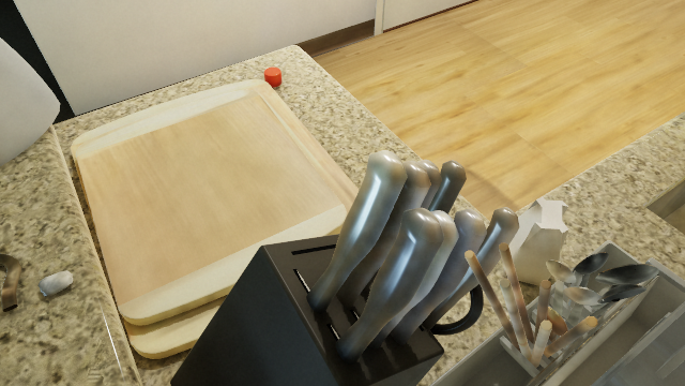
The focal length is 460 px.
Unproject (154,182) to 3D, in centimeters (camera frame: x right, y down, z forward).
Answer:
(-26.4, -1.4, 64.8)

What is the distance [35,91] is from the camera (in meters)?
0.58

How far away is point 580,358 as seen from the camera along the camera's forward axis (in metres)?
0.47

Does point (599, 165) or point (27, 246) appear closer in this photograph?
point (27, 246)

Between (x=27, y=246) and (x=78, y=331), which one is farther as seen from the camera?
(x=27, y=246)

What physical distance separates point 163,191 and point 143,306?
176 millimetres

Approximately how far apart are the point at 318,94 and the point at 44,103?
424 millimetres

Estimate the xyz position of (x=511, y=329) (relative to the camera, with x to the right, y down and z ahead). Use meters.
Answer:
(0.137, 0.111, 0.375)

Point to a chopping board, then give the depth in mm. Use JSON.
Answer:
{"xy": [169, 249], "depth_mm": 572}

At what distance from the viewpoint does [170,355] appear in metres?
0.51

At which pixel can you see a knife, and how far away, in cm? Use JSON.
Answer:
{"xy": [395, 279], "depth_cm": 26.0}

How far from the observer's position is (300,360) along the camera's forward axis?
1.050ft

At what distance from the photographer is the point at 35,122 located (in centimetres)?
58.0

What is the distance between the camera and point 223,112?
753mm

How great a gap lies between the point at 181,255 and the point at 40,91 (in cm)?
28.1

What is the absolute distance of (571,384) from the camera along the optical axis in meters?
0.48

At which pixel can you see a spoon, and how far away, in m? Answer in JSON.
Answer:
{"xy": [557, 271], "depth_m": 0.353}

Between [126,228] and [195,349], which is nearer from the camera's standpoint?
[195,349]

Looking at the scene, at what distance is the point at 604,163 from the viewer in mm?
722

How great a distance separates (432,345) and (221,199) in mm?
377
